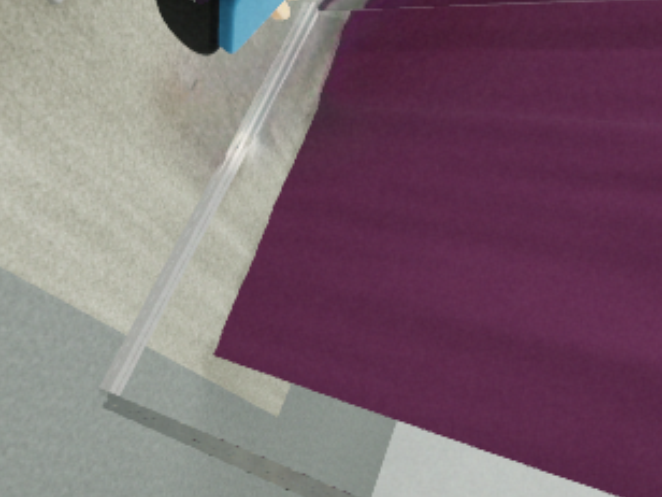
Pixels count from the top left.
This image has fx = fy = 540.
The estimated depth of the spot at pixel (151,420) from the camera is 127.4 cm.
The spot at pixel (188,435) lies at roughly 122.0 cm from the camera.
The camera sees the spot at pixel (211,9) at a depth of 10.4 cm.
